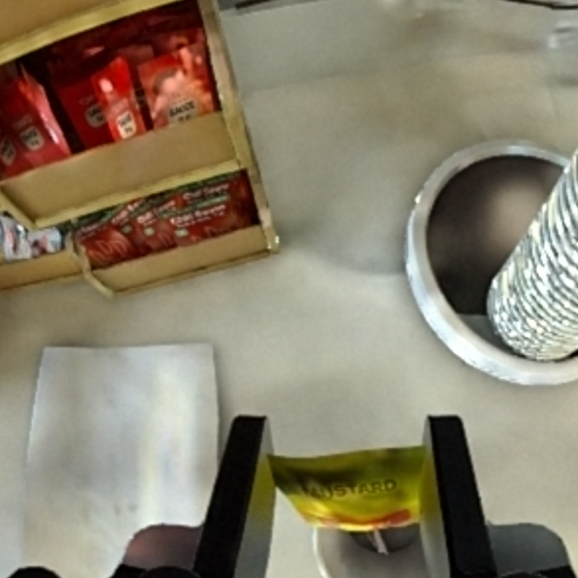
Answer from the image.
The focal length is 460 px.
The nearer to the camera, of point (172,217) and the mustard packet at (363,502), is the mustard packet at (363,502).
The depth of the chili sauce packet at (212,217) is 14 in.
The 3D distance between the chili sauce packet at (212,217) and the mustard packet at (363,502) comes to 11 in.
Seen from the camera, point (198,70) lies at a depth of 10 in.
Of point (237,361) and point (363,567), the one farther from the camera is point (237,361).
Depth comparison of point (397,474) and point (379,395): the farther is point (379,395).
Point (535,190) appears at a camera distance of 14 in.
